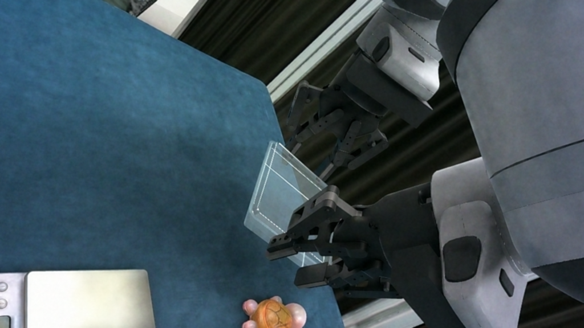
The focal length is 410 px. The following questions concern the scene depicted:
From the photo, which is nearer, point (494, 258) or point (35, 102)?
point (494, 258)

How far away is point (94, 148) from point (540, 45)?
1.303 feet

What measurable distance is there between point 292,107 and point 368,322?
1.199ft

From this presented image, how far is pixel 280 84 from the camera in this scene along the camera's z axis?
853 millimetres

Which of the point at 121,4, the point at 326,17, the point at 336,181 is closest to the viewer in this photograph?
the point at 336,181

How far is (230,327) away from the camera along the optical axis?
41.7 centimetres

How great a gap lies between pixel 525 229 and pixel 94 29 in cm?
53.2

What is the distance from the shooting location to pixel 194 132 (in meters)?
0.549

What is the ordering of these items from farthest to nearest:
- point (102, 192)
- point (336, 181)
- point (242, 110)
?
point (336, 181) > point (242, 110) > point (102, 192)

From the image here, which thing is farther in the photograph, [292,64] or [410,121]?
[292,64]

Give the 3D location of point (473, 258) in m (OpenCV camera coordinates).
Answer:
(0.110, 0.058, 0.247)

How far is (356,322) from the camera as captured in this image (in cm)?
64.5

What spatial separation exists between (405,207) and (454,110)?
1.175ft

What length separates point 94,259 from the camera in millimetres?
356

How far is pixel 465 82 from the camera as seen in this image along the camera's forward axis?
0.697 feet

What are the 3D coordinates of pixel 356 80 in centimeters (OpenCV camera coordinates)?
(6.4, -8.2, 40.0)

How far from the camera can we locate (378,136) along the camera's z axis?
1.670 ft

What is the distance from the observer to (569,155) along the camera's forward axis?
0.165m

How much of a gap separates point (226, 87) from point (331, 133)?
21.2cm

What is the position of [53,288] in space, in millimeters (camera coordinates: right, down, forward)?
(-177, 93, 302)

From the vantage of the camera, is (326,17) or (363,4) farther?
(326,17)

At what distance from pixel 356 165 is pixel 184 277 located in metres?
0.247

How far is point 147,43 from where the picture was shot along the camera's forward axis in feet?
1.922
